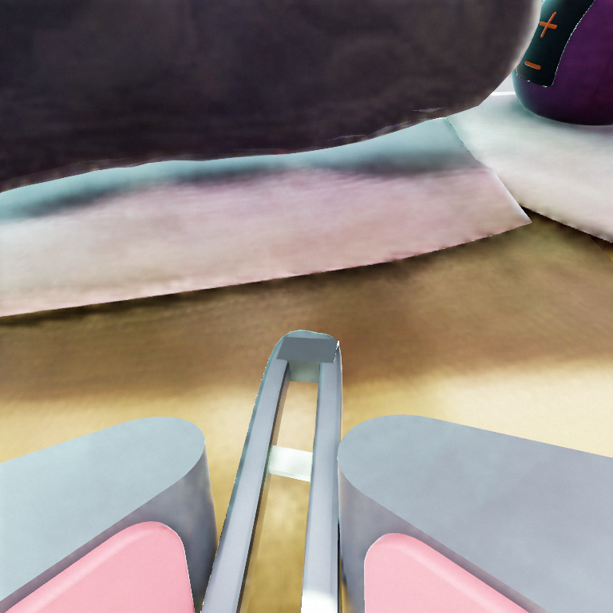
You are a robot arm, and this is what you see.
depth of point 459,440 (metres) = 0.07
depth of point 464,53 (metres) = 0.24
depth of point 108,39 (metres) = 0.21
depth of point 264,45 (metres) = 0.23
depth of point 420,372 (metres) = 0.17
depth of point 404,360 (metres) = 0.17
